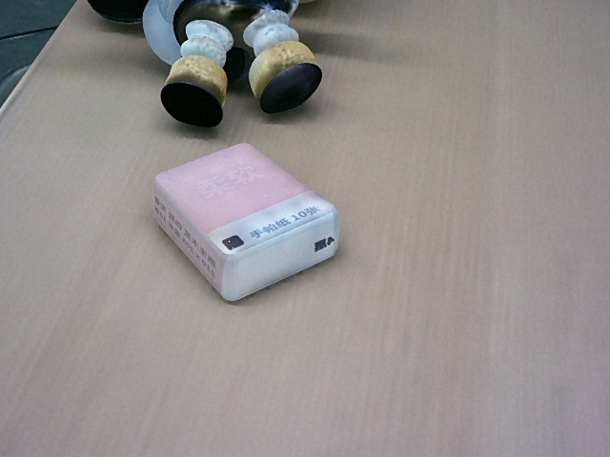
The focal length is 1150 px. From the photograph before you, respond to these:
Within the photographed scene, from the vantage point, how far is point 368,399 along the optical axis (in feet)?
1.474

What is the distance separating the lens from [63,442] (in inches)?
16.69

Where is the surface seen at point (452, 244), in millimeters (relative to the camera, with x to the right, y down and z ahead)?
(68, 7, 533)

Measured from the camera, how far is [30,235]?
0.523m

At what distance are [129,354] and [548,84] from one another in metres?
0.318

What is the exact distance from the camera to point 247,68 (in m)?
0.630

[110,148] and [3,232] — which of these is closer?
[3,232]

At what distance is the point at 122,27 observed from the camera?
0.691 meters

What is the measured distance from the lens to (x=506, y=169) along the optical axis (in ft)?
1.922

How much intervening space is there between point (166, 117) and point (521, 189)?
0.623 ft

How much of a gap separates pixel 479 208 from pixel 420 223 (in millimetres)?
33

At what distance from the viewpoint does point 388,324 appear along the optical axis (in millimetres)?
486

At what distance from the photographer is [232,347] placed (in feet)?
1.541

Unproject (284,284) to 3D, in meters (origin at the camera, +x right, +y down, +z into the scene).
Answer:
(-0.009, 0.024, 0.504)

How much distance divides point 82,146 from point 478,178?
0.202 metres

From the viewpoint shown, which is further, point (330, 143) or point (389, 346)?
point (330, 143)

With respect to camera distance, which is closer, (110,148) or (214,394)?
(214,394)
